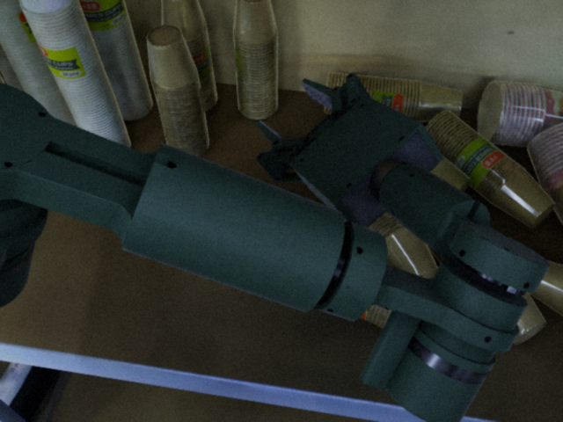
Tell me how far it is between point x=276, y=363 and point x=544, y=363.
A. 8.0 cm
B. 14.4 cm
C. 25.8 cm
C. 25.8 cm
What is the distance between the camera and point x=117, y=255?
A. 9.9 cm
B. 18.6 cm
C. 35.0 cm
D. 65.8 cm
D. 65.8 cm
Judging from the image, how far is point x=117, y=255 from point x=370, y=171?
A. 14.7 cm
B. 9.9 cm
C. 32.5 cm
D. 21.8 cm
C. 32.5 cm
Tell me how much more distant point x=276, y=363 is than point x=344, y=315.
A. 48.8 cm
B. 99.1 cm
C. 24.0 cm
C. 24.0 cm
